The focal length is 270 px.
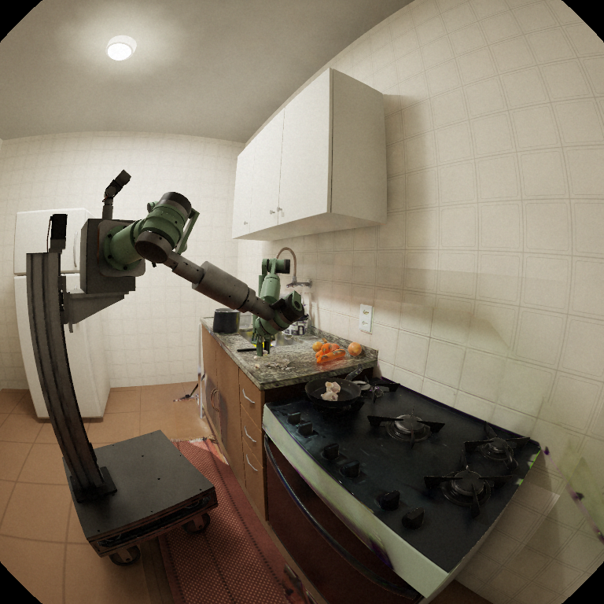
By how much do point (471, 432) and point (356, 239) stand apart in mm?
918

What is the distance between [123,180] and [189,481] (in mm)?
1161

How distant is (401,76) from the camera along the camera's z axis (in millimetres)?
857

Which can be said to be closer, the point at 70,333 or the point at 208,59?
the point at 208,59

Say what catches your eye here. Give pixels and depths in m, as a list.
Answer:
- pan support (475, 509): 0.348 m
- black gas stove knob (410, 523): 0.357 m
- black frying pan (314, 394): 0.871 m
- burner cover (473, 476): 0.435 m

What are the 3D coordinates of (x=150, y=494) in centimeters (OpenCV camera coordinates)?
(-59.0, 75.0, 77.1)

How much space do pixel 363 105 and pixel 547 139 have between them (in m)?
0.737

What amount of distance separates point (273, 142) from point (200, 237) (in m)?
1.562

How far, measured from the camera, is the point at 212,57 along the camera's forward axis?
1.184m

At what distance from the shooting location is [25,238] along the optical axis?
3.955 feet

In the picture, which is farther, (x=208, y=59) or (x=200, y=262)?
(x=200, y=262)

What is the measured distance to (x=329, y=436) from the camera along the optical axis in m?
0.689

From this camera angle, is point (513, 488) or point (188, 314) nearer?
point (513, 488)

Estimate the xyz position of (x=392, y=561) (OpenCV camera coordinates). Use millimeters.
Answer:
(172, 495, 335)

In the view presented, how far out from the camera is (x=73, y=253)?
4.603 ft

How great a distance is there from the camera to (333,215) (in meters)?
0.946

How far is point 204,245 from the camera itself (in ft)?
8.516

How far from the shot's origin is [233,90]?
1.603 metres
